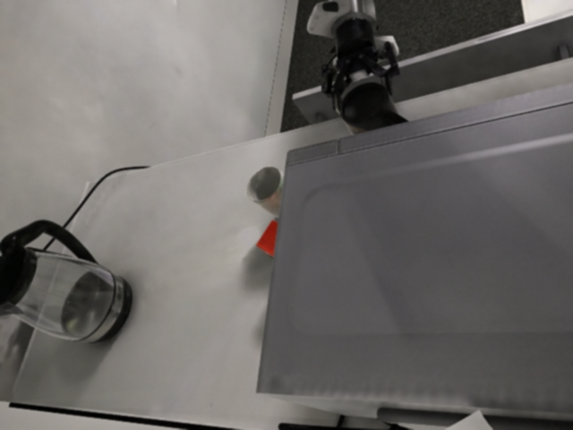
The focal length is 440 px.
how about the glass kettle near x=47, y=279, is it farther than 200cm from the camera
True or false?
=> False.
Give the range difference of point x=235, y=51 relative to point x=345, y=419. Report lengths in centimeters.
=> 141.4cm.
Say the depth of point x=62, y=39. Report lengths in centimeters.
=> 123.8cm.
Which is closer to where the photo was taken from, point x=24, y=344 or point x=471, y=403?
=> Point x=471, y=403.
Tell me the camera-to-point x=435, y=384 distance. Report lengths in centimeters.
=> 34.7cm.
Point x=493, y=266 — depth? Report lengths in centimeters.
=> 36.5cm.
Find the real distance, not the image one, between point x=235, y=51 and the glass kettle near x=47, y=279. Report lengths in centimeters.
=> 152.8cm.
